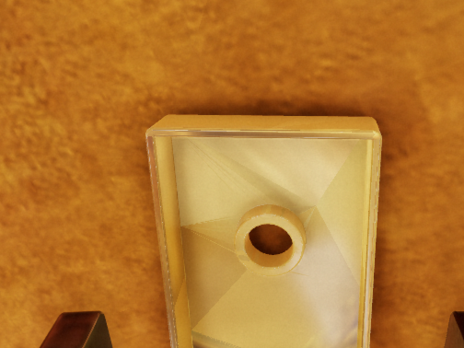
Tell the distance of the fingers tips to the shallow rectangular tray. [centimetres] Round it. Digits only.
1
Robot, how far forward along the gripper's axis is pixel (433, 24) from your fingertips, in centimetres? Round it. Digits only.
2
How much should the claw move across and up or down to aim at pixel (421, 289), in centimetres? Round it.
3 to the right / 0 up
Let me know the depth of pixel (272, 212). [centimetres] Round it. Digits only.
9
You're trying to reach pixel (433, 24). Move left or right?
right
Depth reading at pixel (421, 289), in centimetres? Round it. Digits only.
10
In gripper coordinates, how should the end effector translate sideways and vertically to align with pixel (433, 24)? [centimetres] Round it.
3 to the right / 5 up
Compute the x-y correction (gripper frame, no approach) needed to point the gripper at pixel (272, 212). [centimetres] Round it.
0 to the left / 2 up
